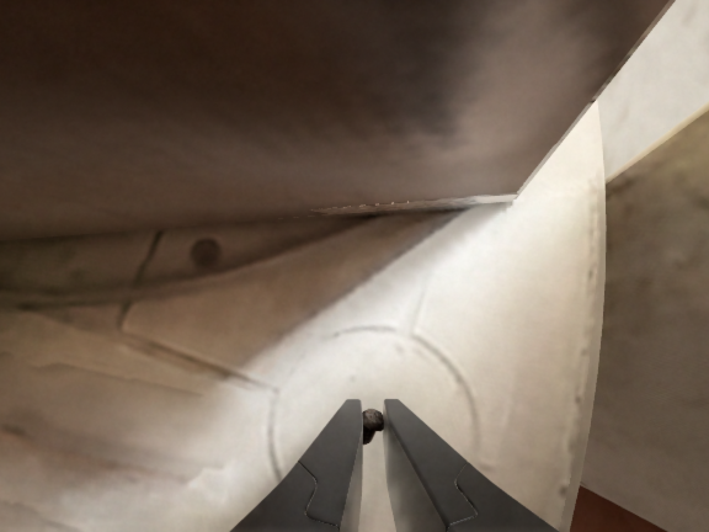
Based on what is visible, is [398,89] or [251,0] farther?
[398,89]

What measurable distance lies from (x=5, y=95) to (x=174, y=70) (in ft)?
0.105

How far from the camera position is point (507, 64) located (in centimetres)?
7.9

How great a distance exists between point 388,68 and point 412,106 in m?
0.014

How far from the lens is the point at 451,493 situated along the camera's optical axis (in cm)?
6.7

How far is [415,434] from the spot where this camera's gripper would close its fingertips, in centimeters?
2.6

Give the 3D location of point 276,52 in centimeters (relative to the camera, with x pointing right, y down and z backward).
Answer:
(-1.3, -3.6, -7.0)

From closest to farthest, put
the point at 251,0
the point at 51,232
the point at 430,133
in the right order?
1. the point at 251,0
2. the point at 430,133
3. the point at 51,232

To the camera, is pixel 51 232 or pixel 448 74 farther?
pixel 51 232

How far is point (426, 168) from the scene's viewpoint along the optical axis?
0.119 metres

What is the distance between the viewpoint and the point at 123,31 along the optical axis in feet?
0.204

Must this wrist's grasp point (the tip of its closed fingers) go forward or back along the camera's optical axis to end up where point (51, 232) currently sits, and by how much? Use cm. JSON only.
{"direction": "forward", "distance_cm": 2.9}

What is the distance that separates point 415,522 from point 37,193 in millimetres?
125

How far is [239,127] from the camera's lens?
0.090m

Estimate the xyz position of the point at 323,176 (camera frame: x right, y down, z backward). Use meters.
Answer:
(-0.009, -0.026, -0.118)

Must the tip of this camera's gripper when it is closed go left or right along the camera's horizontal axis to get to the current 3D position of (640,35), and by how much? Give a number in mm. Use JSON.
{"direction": "right", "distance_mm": 47}

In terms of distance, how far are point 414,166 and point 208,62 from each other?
64 millimetres

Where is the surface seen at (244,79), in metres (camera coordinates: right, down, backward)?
(-0.020, -0.034, -0.075)

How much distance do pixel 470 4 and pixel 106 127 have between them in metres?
0.074

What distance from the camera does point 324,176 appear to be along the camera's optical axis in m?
0.118

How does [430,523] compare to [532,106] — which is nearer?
[430,523]

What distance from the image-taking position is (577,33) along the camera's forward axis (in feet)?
0.238

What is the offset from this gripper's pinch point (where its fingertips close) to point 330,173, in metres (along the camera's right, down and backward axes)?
(-0.011, -0.068, -0.004)

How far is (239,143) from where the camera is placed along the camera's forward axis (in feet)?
0.316

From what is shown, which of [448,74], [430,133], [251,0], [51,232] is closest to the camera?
[251,0]

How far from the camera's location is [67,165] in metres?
0.099
